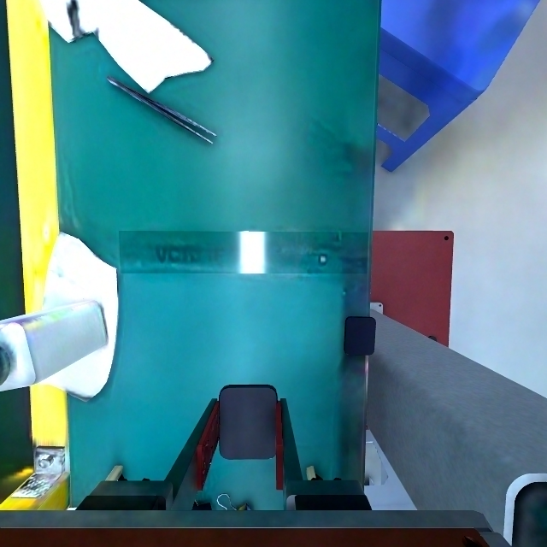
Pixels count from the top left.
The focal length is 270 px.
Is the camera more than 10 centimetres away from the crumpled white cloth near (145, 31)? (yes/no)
yes
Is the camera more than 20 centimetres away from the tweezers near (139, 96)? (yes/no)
yes
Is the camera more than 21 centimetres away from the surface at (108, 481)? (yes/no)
no
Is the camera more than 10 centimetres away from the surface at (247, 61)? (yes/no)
yes
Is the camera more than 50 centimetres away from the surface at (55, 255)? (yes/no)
no
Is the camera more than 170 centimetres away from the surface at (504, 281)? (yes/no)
no
